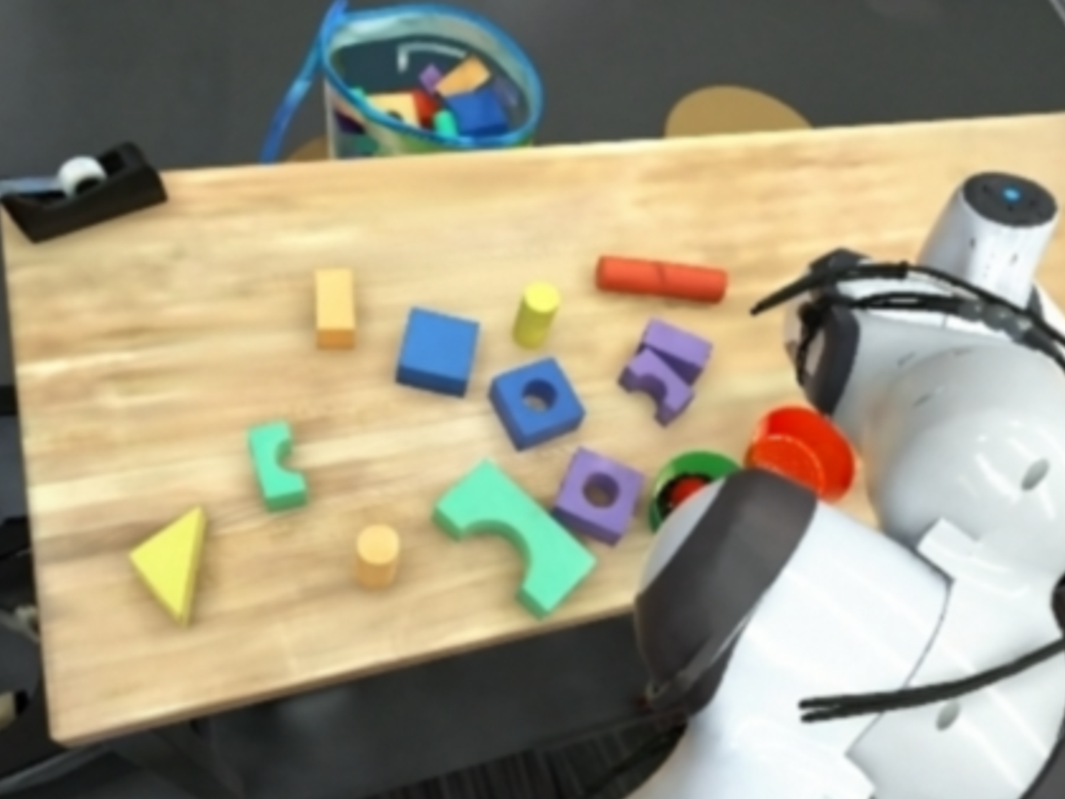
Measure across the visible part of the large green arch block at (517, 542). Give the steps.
True span ≈ 15.3 cm
Edge pixels: (456, 485), (570, 592)
Apparent span = √((570 - 456)² + (592 - 485)²) = 156 px
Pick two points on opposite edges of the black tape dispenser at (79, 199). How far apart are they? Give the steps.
True span ≈ 6.9 cm
Edge pixels: (69, 160), (87, 228)
Apparent span = √((87 - 69)² + (228 - 160)²) = 70 px
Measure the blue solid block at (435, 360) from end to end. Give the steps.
True span ≈ 8.3 cm
Edge pixels: (428, 390), (446, 315)
Apparent span = √((446 - 428)² + (390 - 315)²) = 77 px
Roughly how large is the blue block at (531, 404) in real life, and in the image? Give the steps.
True span ≈ 8.4 cm
Edge pixels: (500, 420), (570, 385)
Apparent span = √((570 - 500)² + (420 - 385)²) = 78 px
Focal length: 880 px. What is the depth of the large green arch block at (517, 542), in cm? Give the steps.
Distance from the camera = focal length · true span / apparent span = 880 · 15.3 / 156 = 86.3 cm
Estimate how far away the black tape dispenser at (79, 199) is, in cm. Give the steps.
Distance from the camera = focal length · true span / apparent span = 880 · 6.9 / 70 = 86.7 cm
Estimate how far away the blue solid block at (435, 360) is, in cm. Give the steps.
Distance from the camera = focal length · true span / apparent span = 880 · 8.3 / 77 = 94.9 cm
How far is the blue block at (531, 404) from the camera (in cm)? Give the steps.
Distance from the camera = focal length · true span / apparent span = 880 · 8.4 / 78 = 94.8 cm
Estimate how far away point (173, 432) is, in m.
0.864
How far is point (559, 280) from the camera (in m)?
1.035
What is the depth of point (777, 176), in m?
1.179
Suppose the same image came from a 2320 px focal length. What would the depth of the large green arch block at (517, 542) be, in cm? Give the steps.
Distance from the camera = focal length · true span / apparent span = 2320 · 15.3 / 156 = 227.5 cm
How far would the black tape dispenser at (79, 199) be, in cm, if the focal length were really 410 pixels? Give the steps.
Distance from the camera = focal length · true span / apparent span = 410 · 6.9 / 70 = 40.4 cm
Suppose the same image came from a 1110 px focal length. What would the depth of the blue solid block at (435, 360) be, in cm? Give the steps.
Distance from the camera = focal length · true span / apparent span = 1110 · 8.3 / 77 = 119.6 cm
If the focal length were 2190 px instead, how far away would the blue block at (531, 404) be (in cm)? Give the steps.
Distance from the camera = focal length · true span / apparent span = 2190 · 8.4 / 78 = 235.8 cm
